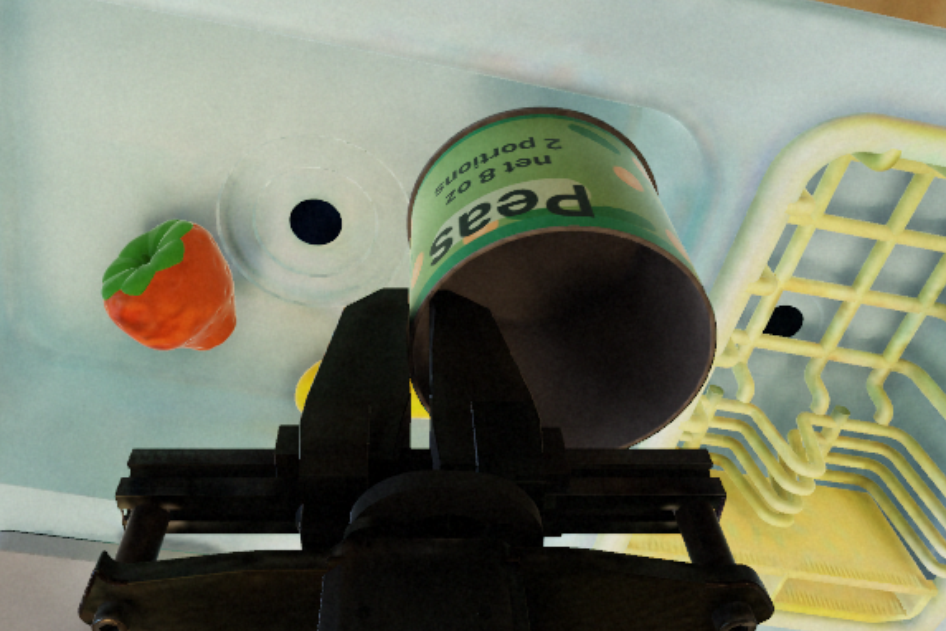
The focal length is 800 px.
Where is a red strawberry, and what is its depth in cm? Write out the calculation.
Location: (180, 296)
Edges: (102, 284), (234, 284)
Span in pixels = 234 - 102 = 132 px
Real span ≈ 4.0 cm
Distance from the camera = focal length * real span / span in pixels = 800 * 4.0 / 132 = 24.2 cm
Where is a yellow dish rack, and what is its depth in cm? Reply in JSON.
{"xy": [826, 557], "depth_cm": 27.6}
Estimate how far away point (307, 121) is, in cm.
25.6
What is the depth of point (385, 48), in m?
0.19
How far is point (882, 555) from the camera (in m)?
0.28
